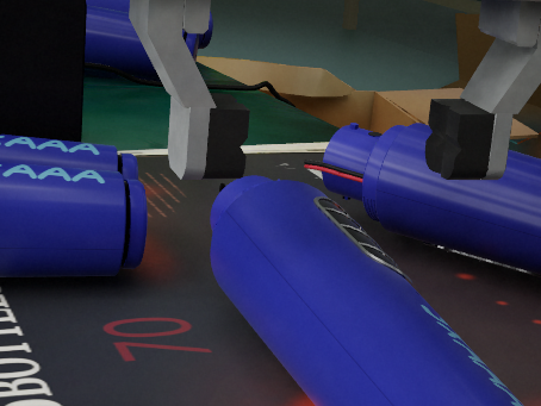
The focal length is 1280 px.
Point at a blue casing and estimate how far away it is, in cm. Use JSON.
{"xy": [335, 298], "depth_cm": 30.0}
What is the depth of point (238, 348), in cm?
35.4
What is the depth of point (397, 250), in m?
0.453
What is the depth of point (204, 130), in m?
0.291
